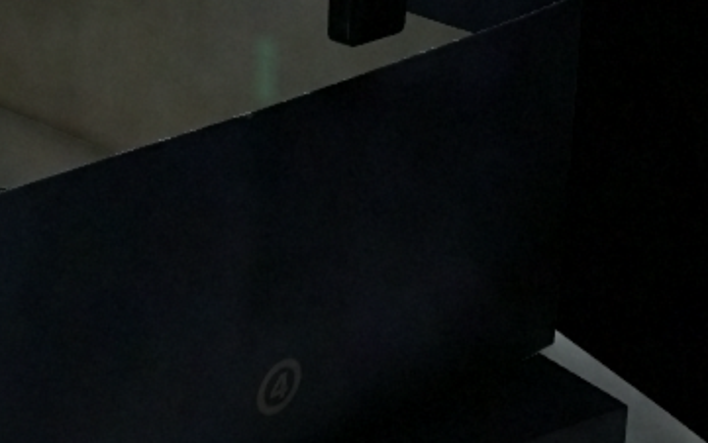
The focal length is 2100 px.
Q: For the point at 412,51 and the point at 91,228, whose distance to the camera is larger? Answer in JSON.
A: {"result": "point at 412,51"}
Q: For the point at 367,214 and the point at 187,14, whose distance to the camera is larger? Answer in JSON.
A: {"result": "point at 187,14"}
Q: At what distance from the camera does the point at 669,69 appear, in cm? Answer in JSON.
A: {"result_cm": 63.3}
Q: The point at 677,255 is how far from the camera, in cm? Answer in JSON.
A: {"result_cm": 63.7}
